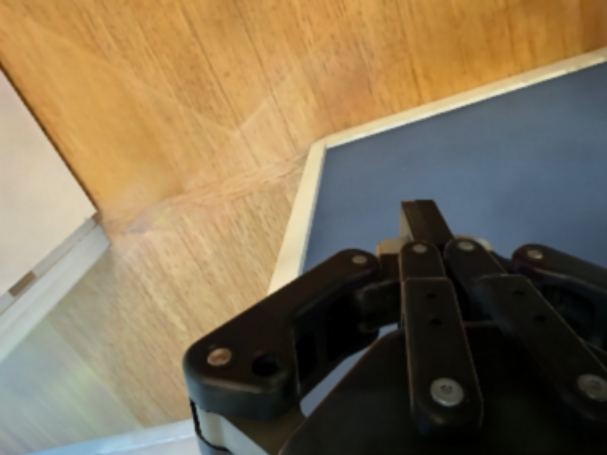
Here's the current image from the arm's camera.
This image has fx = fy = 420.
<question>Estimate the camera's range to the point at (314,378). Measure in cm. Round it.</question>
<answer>11 cm</answer>
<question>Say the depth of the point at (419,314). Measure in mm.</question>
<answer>89 mm</answer>
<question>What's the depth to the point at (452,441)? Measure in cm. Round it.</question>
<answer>7 cm</answer>
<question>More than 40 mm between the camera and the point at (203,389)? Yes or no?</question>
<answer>yes</answer>
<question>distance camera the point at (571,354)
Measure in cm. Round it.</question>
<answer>7 cm</answer>
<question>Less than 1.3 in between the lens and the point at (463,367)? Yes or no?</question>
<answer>no</answer>
